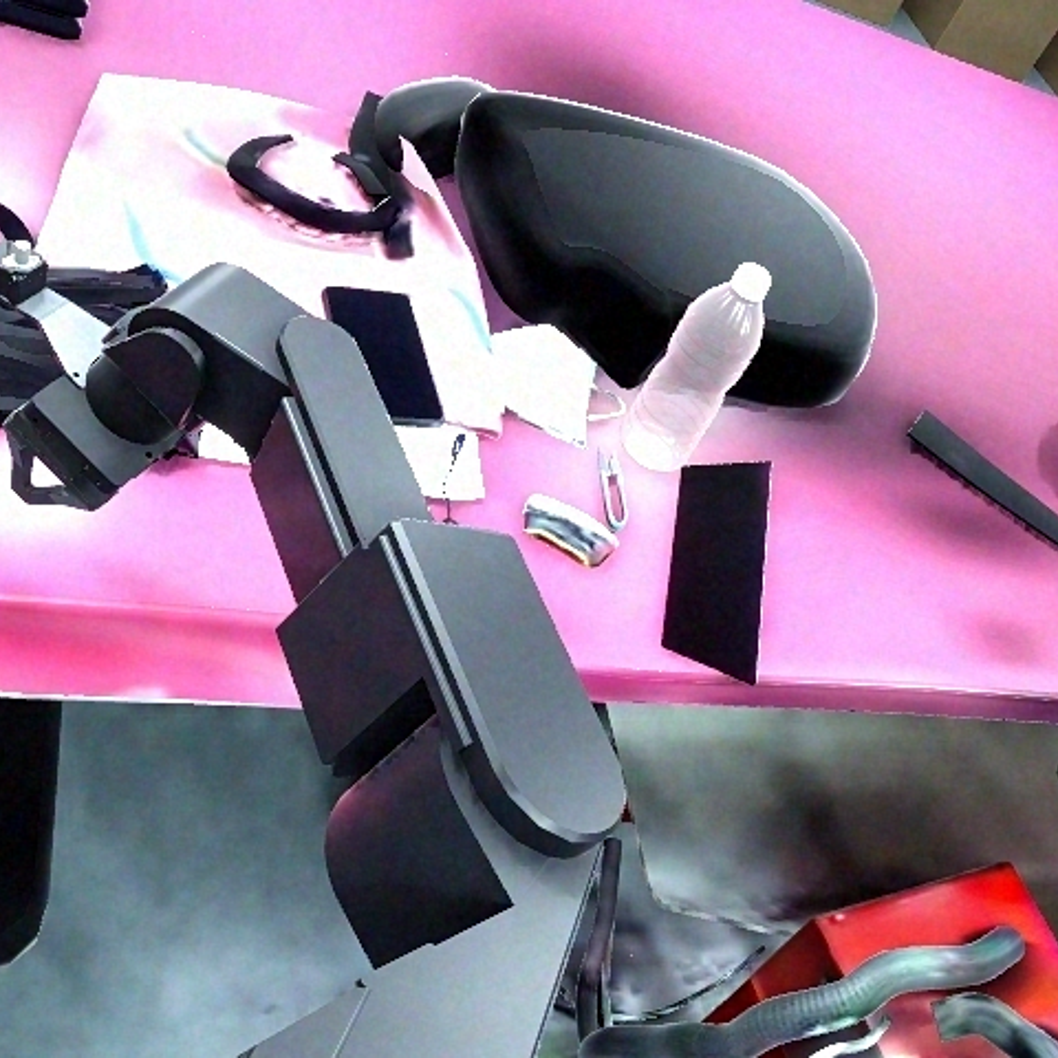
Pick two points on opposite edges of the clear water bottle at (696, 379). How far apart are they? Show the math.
True size ≈ 6.1 cm
Edge pixels: (663, 359), (722, 396)
Size in the image = √((722 - 663)² + (396 - 359)²) = 70 px
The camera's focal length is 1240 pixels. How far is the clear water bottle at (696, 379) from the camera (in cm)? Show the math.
Distance = focal length · true size / size in the image = 1240 · 6.1 / 70 = 108.1 cm
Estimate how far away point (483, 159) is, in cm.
126.3
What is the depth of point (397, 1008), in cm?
42.1
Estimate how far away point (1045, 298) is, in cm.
183.1
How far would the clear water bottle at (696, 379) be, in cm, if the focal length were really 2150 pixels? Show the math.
Distance = focal length · true size / size in the image = 2150 · 6.1 / 70 = 187.4 cm
